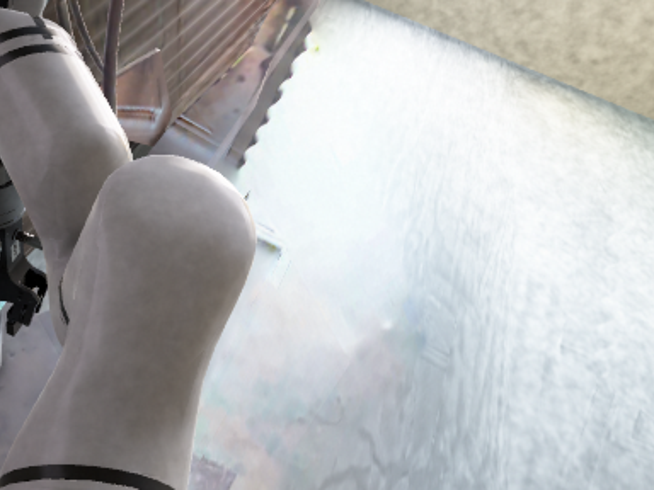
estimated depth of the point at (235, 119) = 2251 millimeters
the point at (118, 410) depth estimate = 254 millimeters
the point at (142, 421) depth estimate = 258 millimeters
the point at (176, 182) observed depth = 286 millimeters
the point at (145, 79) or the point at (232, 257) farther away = The point at (145, 79)
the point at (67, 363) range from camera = 260 millimeters
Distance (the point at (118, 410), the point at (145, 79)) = 1667 millimeters
